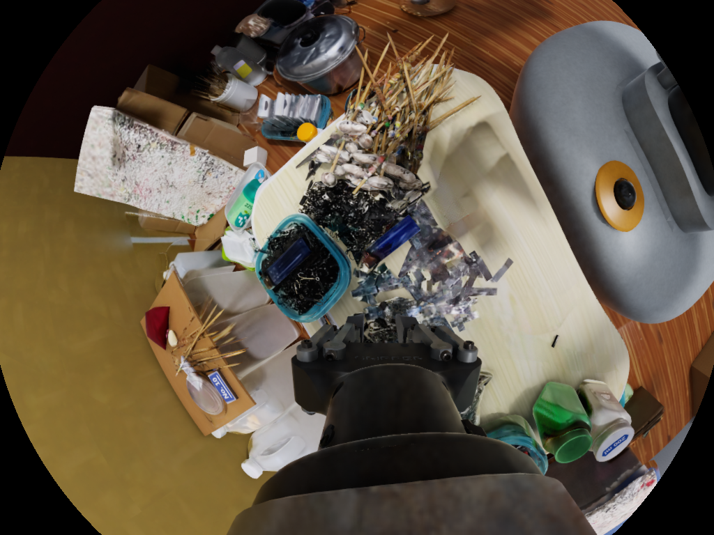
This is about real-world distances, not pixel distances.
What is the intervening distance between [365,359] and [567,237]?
40.0cm

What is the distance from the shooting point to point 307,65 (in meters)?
0.463

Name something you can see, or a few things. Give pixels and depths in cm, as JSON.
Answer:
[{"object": "dark red cloth", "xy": [153, 327], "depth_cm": 44.0}, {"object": "speckled foam board", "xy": [182, 177], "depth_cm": 58.9}, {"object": "metal pot lid", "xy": [325, 30], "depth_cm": 42.7}, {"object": "green jar", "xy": [556, 435], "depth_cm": 17.8}]

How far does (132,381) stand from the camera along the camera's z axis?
1.272 feet

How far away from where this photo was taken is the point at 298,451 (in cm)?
41.3

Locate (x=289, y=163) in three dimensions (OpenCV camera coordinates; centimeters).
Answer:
(-10.3, -16.0, 36.0)

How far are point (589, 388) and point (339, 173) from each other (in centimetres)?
43.7

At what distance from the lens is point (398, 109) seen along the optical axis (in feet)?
0.857

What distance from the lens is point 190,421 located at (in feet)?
1.440

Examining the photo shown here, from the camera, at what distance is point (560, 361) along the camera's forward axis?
24.8 centimetres

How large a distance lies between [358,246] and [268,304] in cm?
48.6

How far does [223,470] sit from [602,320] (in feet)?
2.545

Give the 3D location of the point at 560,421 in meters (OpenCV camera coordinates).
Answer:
(0.227, 0.172, 0.183)

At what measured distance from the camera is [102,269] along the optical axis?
477 millimetres

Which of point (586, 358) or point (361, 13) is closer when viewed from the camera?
point (586, 358)

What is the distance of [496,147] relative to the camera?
0.844ft

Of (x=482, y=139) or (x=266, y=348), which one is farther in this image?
(x=266, y=348)

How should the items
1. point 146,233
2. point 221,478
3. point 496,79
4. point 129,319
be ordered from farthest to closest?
point 146,233 → point 129,319 → point 496,79 → point 221,478
